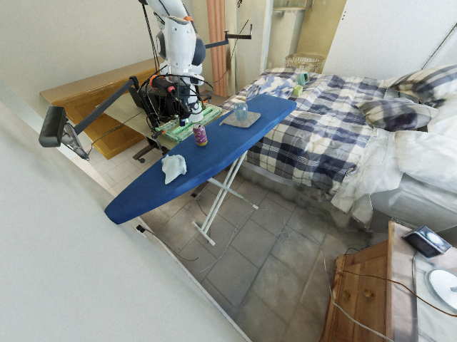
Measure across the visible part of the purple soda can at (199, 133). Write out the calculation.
Real span ≈ 12.3 cm
Edges: (197, 123), (202, 145)
Span in pixels = √((202 − 197)² + (145 − 123)²) = 23 px
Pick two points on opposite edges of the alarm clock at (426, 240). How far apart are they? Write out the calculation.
Real span ≈ 10.6 cm
Edges: (417, 251), (434, 232)
Span in pixels = √((434 − 417)² + (251 − 232)²) = 25 px
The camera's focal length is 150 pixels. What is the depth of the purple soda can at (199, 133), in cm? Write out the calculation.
Depth = focal length × real span ÷ span in pixels = 150 × 12.3 ÷ 23 = 80.2 cm
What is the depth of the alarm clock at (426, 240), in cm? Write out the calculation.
Depth = focal length × real span ÷ span in pixels = 150 × 10.6 ÷ 25 = 63.6 cm
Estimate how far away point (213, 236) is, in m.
1.419
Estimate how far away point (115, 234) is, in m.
0.513
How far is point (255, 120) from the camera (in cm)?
99.6
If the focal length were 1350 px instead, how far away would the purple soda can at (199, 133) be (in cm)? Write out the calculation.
Depth = focal length × real span ÷ span in pixels = 1350 × 12.3 ÷ 23 = 722.0 cm
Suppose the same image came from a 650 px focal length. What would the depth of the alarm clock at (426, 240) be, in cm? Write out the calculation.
Depth = focal length × real span ÷ span in pixels = 650 × 10.6 ÷ 25 = 275.6 cm
